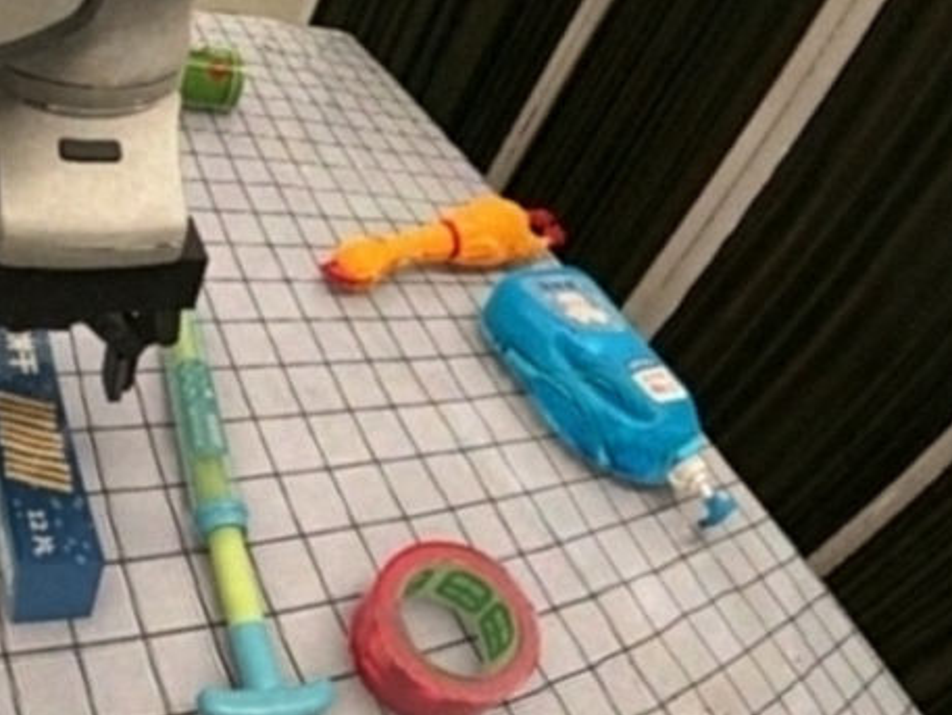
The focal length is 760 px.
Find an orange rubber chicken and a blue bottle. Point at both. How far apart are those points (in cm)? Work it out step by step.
Orange rubber chicken: pixel (492, 226), depth ≈ 76.6 cm
Blue bottle: pixel (586, 401), depth ≈ 60.9 cm
Offset across the image ≈ 16.8 cm
Depth offset = 76.6 - 60.9 = 15.7 cm
Distance = √(offset across the image² + depth offset²) = √(16.8² + 15.7²) = 23.0 cm
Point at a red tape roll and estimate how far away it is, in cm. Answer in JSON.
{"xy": [438, 561], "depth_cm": 44.1}
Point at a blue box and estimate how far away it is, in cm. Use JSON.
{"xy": [34, 434], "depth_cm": 37.6}
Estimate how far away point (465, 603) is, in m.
0.464
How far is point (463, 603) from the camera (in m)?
0.464
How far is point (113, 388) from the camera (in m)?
0.384
